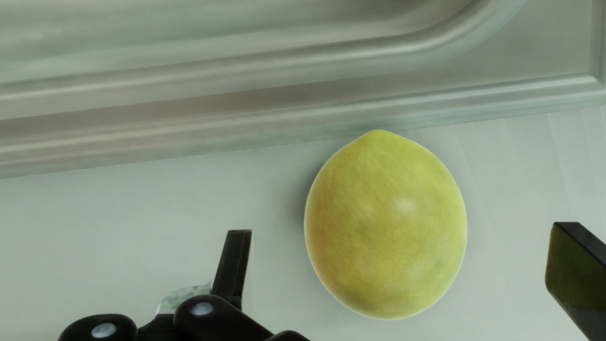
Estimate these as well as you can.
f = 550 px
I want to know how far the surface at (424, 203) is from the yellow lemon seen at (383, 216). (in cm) Looks like 1.4 centimeters.
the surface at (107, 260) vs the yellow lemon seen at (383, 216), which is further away It's the surface at (107, 260).
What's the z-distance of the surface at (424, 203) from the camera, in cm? Close to 17.2 centimeters.
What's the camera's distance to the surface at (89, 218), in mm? 225 millimeters from the camera.
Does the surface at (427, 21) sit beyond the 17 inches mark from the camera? no
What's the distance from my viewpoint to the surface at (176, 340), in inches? Somewhere near 4.3 inches.
